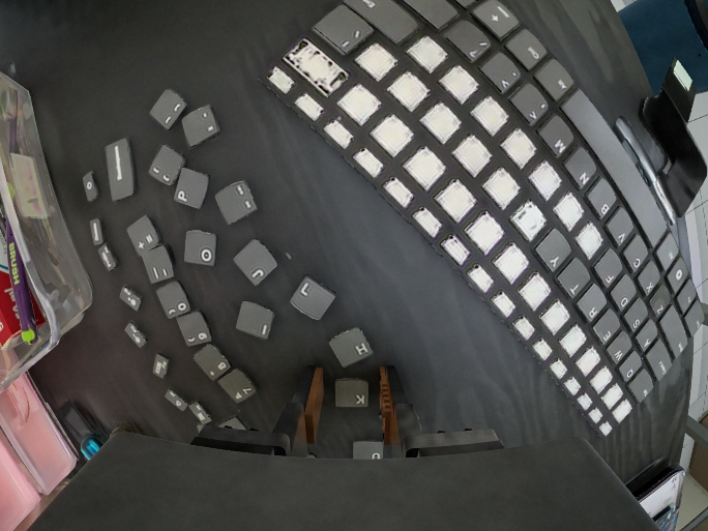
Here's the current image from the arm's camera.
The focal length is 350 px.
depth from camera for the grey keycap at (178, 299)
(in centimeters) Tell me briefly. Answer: The estimated depth of the grey keycap at (178, 299) from the camera is 15.1 cm.
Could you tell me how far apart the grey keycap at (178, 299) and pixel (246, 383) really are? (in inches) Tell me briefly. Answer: The real-world distance between the grey keycap at (178, 299) and pixel (246, 383) is approximately 2.0 in.
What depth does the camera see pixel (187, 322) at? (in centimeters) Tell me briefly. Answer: The range from the camera to pixel (187, 322) is 15.3 cm.
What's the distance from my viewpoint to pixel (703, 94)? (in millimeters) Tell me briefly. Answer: The distance from the camera to pixel (703, 94) is 762 mm.
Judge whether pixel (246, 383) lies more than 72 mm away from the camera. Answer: yes
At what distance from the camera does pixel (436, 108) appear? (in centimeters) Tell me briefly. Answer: The z-distance from the camera to pixel (436, 108) is 13.4 cm.
